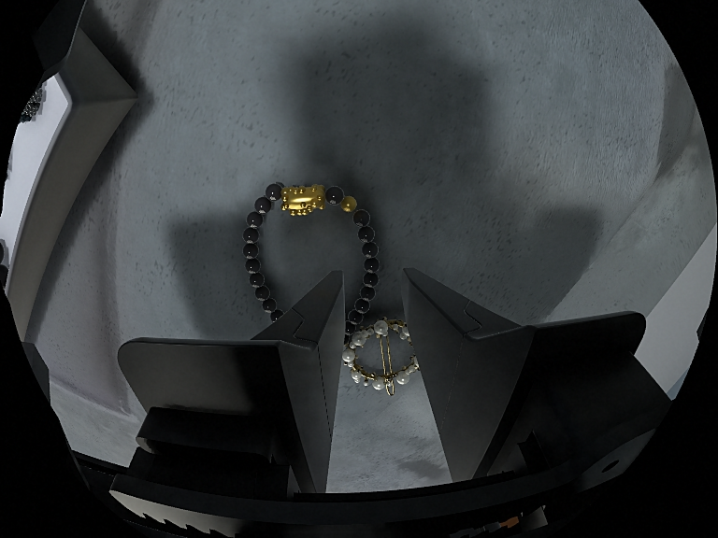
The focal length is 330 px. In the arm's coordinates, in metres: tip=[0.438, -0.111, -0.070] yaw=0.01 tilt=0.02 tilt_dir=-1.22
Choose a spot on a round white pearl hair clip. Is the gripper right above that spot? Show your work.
Round white pearl hair clip: pixel (404, 378)
Where the gripper would land: (370, 272)
Gap right in the image ≈ 0.015 m
Gap up in the image ≈ -0.059 m
Image right, in the arm's axes = (cos(yaw), sin(yaw)) = (cos(0.01), sin(0.01)) = (1.000, 0.010)
Image up, in the arm's axes = (-sin(yaw), cos(yaw)) = (-0.010, 1.000)
Move = gap right · image right + gap up · image up = 0.015 · (1.000, 0.010) + (-0.059) · (-0.010, 1.000) = (0.016, -0.059) m
Goal = tip + move = (0.438, -0.111) + (0.016, -0.059) = (0.454, -0.170) m
Distance to move = √(0.016² + (-0.059)²) = 0.061 m
Lined up (within 0.02 m)? 0.061 ≥ 0.02, so no
